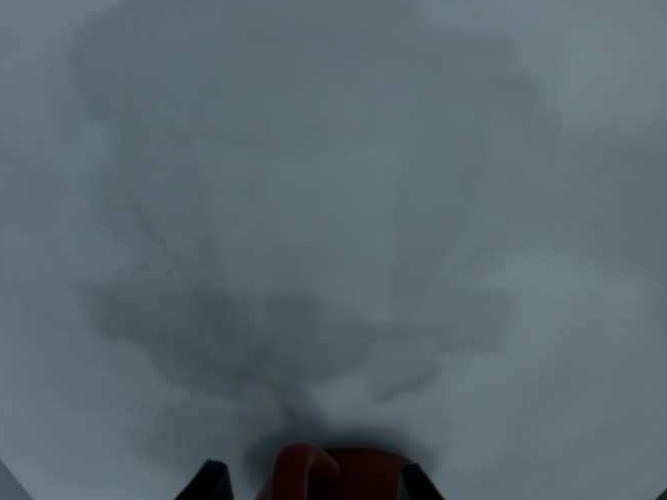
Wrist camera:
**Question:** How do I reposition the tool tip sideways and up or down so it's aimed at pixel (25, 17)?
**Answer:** 9.1 cm left / 14.2 cm up

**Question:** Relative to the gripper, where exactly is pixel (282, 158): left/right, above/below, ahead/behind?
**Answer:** 0.8 cm left / 9.3 cm up / 2.0 cm forward

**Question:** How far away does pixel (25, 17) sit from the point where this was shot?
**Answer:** 8.6 cm

